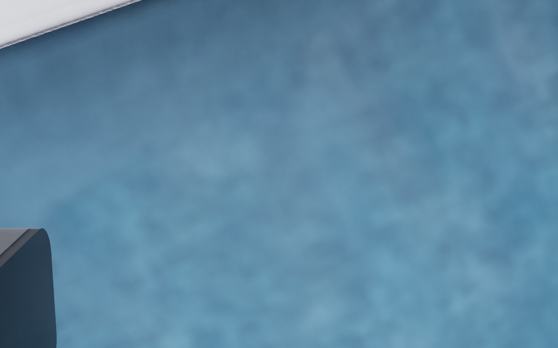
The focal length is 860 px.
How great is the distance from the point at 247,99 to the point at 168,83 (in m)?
0.02

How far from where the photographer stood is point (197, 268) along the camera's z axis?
0.21 m

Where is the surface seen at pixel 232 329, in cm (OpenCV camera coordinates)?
(-1.1, 3.9, 21.2)

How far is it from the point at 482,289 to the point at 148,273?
0.09 m

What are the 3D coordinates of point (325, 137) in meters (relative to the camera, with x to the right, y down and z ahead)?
(0.011, -0.009, 0.207)

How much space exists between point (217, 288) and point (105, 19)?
69 millimetres

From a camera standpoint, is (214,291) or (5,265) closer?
(5,265)

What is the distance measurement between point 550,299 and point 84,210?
0.12 meters

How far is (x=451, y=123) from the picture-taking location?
0.21 metres

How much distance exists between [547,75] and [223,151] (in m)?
0.08

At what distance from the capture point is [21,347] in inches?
4.32

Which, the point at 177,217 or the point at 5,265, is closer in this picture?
the point at 5,265

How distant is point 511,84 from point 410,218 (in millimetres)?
42

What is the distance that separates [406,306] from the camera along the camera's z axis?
0.715ft

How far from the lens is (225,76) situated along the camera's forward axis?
20.1 centimetres

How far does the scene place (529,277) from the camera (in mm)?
222

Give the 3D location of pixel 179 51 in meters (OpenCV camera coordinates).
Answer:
(-0.023, -0.028, 0.199)

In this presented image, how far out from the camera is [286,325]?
214 mm

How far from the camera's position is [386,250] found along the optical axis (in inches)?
8.45

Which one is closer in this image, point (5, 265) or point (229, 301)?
point (5, 265)

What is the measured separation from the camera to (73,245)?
0.20 m
